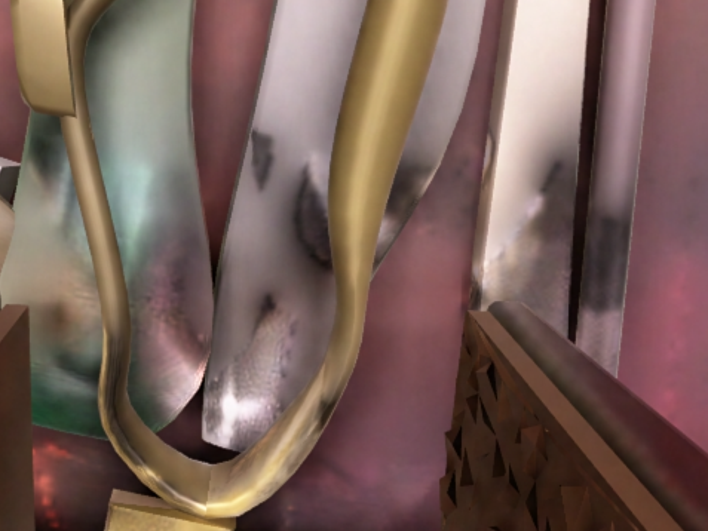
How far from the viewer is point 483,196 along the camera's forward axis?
123 millimetres

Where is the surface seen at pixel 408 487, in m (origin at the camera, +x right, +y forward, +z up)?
(0.008, 0.134, -0.032)

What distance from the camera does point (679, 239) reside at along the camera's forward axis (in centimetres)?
13.1

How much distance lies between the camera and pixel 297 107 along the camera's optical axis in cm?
10.8

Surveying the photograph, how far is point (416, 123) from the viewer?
0.111 metres

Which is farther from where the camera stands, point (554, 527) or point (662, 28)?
point (662, 28)

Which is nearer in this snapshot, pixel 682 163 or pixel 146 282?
pixel 146 282

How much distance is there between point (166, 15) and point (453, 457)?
5.5 cm

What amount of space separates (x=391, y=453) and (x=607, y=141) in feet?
0.170

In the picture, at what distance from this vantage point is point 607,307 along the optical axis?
0.120 m

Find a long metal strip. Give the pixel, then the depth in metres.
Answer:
(527, 134), 0.119 metres

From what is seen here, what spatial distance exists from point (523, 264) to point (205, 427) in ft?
0.153

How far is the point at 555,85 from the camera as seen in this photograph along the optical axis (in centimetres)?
11.8

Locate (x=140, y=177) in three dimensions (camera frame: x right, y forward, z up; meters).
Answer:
(-0.023, 0.099, 0.010)

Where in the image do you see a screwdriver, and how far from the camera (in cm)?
(615,111), 11.5 cm

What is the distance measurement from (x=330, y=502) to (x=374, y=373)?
21 millimetres

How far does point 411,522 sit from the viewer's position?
0.135 metres

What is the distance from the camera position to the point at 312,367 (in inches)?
4.58

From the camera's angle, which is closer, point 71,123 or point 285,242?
point 71,123
